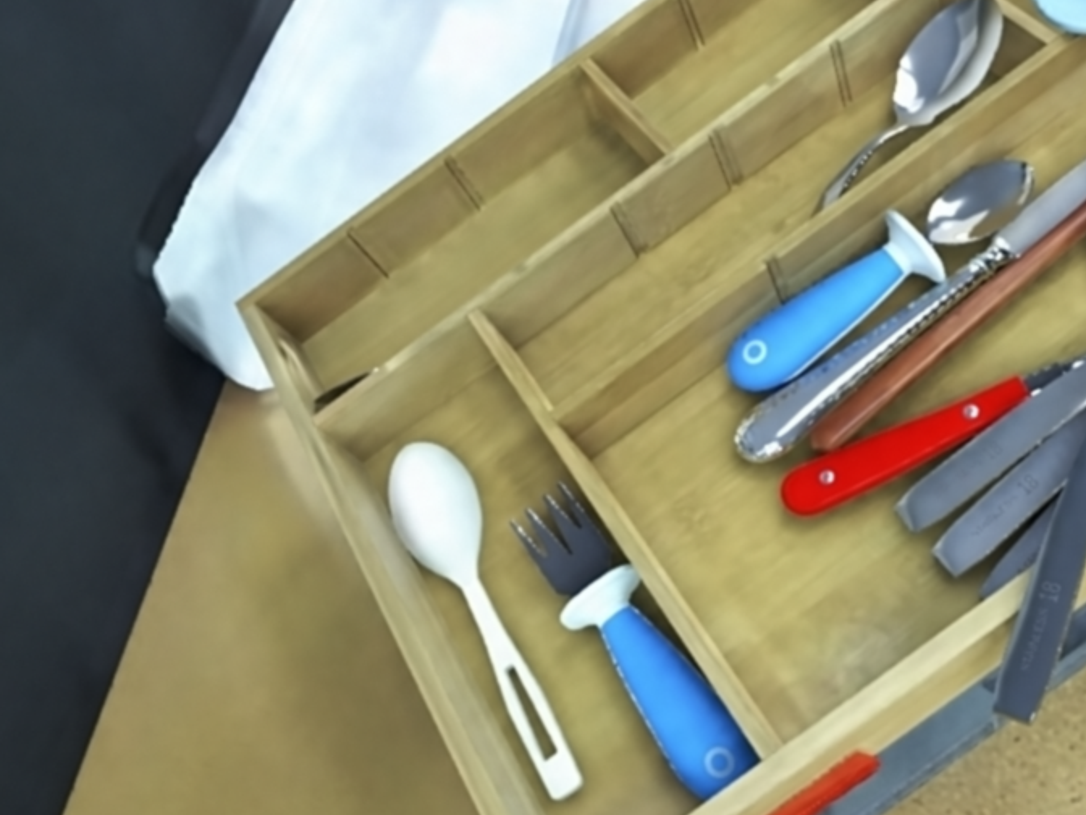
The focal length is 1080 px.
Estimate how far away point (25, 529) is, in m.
0.576
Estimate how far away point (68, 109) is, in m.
0.593
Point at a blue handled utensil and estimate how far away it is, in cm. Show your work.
Location: (799, 330)
Edges: (727, 367), (1032, 170)
Span in the image = sqrt((1032 - 727)^2 + (367 - 170)^2) = 363 px
True span: about 13.1 cm
Depth = focal length * true span / span in the image = 1080 * 13.1 / 363 = 39.0 cm
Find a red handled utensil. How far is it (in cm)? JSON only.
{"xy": [918, 442], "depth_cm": 36.0}
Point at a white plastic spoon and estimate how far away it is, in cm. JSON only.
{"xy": [416, 477], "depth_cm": 42.2}
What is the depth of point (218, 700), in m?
0.569
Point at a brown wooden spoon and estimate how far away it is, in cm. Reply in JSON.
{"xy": [1025, 267], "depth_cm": 37.5}
